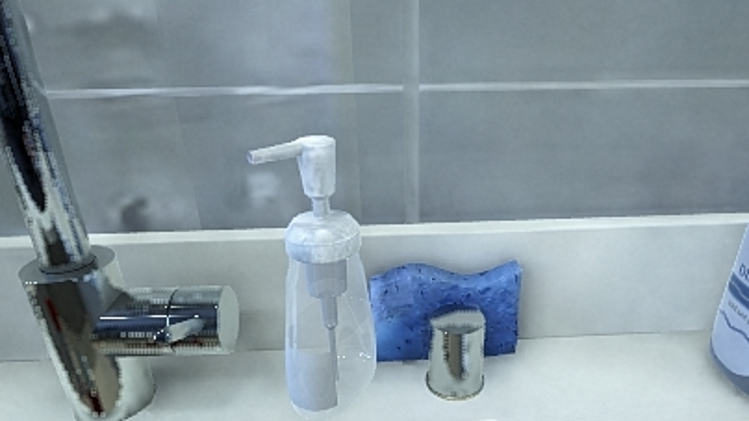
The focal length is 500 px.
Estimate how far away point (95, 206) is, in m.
0.368
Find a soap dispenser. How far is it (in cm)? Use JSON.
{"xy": [325, 327], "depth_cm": 31.6}
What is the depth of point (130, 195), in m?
0.367
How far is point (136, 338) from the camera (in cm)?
31.5
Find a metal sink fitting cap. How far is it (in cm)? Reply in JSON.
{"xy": [453, 381], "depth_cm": 35.7}
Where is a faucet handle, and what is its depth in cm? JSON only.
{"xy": [199, 318], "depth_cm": 31.6}
